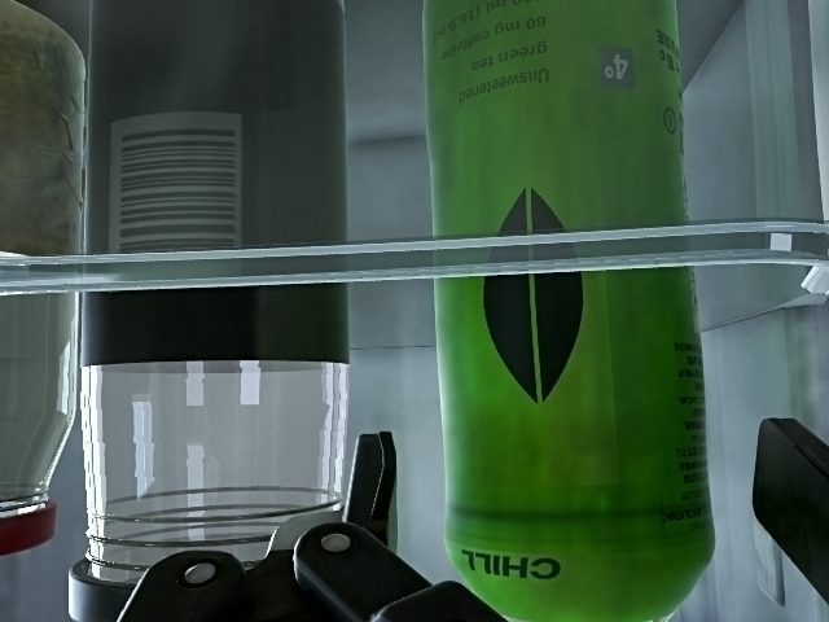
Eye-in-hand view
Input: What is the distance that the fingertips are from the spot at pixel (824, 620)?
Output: 9.5 cm
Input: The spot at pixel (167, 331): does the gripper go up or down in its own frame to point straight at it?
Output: up
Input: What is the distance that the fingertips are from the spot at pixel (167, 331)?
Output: 9.0 cm
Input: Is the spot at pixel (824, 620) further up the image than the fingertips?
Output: no
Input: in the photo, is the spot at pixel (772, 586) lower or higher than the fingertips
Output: lower
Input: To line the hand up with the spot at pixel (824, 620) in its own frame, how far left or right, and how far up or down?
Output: right: 7.4 cm; down: 5.7 cm
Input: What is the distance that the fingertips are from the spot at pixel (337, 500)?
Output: 5.9 cm
